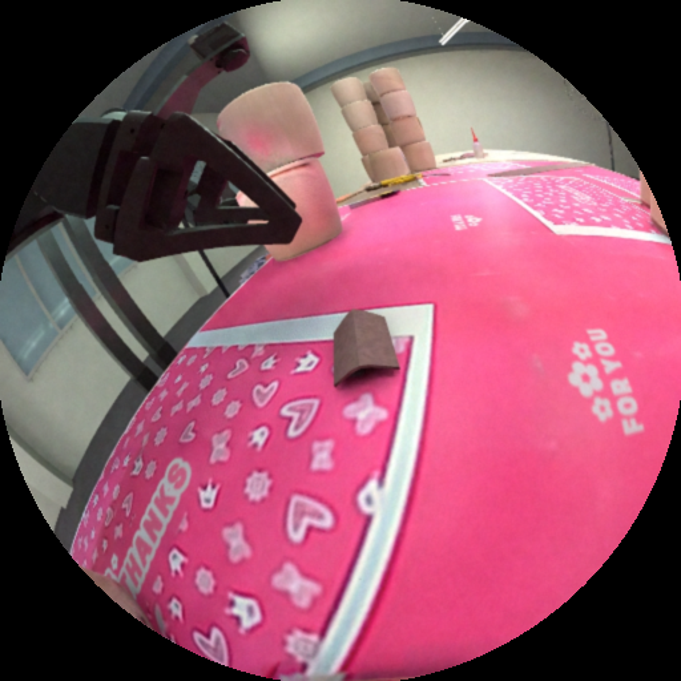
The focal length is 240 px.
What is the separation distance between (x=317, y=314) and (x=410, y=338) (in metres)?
0.082

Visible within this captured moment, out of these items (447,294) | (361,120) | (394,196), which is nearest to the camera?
(447,294)

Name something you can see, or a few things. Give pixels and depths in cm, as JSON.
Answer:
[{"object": "pinkish-beige cylinder", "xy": [355, 113], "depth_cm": 66.4}, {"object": "pale cylinder", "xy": [285, 124], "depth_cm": 21.0}]

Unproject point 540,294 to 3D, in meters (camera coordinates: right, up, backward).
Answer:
(0.122, 0.028, -0.107)

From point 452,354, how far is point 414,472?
59mm

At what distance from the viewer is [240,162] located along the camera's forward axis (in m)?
0.072

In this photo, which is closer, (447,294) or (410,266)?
(447,294)

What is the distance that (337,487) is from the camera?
8.0cm

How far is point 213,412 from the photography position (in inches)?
5.56

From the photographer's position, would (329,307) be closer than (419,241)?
Yes

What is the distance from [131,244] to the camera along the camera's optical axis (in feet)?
0.221

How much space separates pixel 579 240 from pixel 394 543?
266 mm

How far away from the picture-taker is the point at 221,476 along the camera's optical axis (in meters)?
0.100

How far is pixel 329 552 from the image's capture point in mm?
61

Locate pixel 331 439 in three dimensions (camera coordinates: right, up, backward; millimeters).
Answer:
(-4, -43, -98)

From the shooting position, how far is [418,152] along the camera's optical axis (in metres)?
0.746

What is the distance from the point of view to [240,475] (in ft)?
0.321
